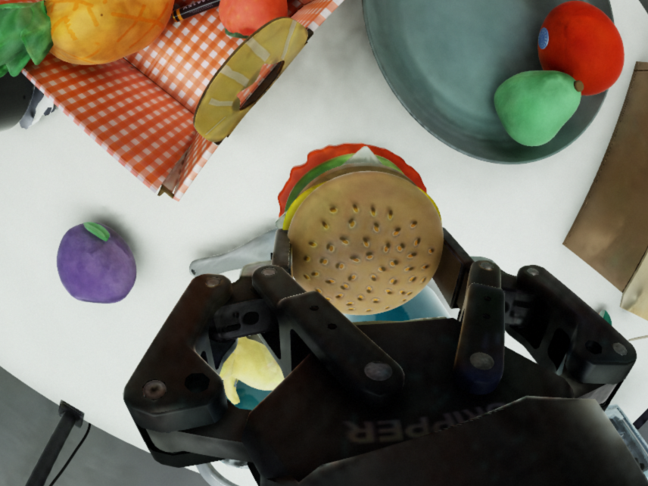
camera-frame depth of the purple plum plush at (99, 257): 27.8 centimeters
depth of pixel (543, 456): 3.3 centimeters
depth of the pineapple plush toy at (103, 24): 16.4 centimeters
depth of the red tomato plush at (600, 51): 19.5 centimeters
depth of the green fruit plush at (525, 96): 23.6 centimeters
